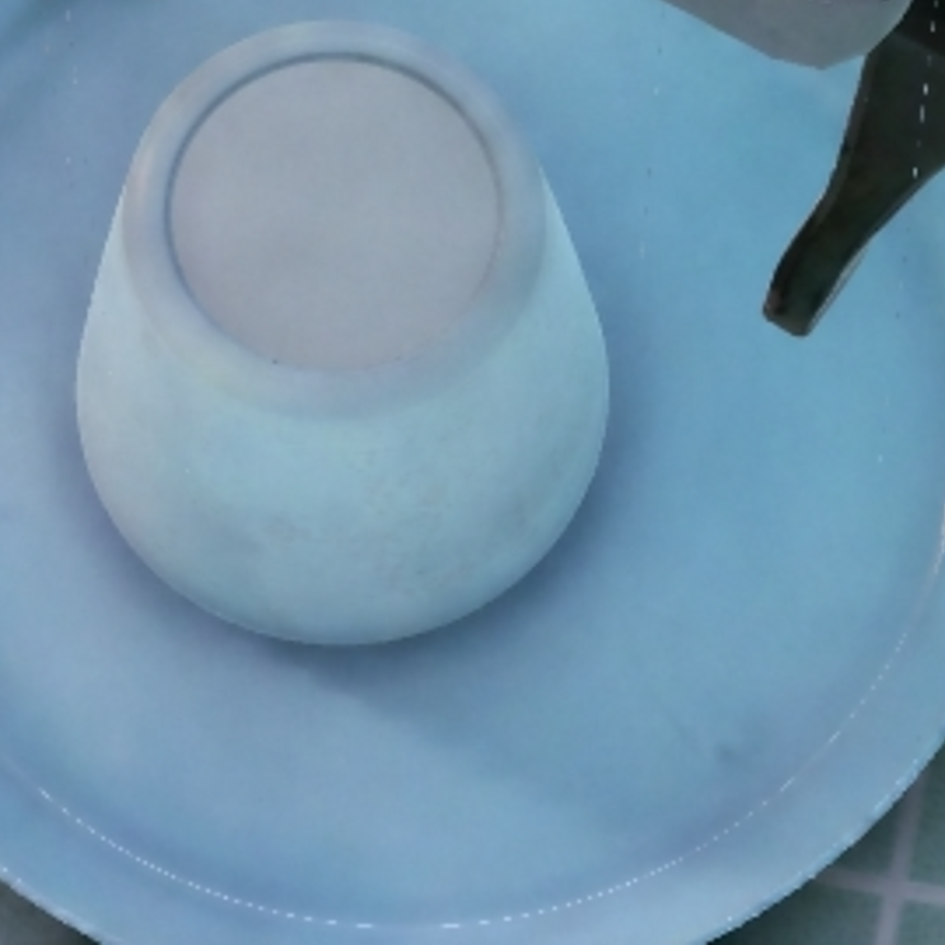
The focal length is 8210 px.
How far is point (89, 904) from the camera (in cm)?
113.6
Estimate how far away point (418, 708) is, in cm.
116.0
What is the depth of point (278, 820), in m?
1.15
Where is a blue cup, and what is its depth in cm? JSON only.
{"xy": [362, 190], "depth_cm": 109.7}
